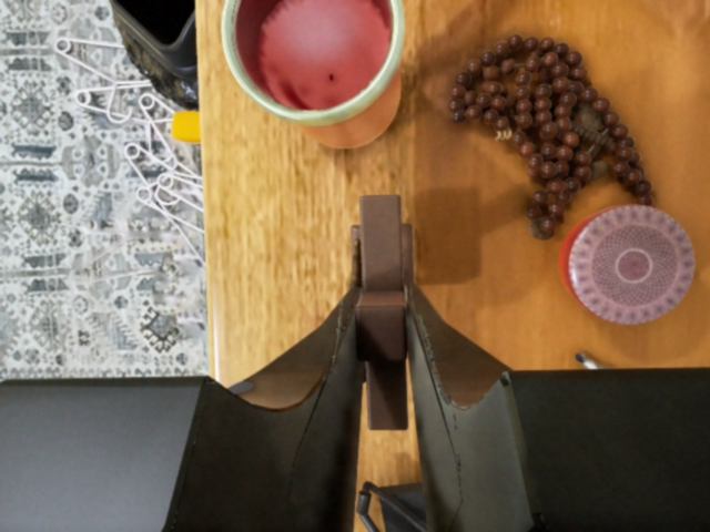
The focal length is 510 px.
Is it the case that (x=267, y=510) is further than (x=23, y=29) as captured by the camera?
No

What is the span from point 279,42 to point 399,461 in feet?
0.853

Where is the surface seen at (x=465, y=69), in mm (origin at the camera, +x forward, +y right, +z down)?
(307, 66, -118)

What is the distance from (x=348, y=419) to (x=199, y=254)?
1221 mm

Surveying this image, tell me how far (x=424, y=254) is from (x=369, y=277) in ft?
0.580

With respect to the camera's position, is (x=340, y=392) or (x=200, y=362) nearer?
(x=340, y=392)

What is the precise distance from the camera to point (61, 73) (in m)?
1.272

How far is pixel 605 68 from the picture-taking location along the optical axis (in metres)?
0.298

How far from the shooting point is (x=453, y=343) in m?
0.096

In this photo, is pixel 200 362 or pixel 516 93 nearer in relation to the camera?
pixel 516 93

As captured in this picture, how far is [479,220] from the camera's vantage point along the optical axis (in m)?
0.314

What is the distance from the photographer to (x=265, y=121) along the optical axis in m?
0.323

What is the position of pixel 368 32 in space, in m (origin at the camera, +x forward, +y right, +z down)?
(0.252, 0.007, -0.115)

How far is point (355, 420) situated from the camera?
0.124 m

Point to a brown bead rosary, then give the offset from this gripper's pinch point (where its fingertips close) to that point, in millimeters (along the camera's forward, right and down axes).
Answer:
(570, 131), offset (152, 118, -82)

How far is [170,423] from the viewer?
0.035m

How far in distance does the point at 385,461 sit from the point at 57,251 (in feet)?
4.164

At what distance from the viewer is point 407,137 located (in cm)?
31.4
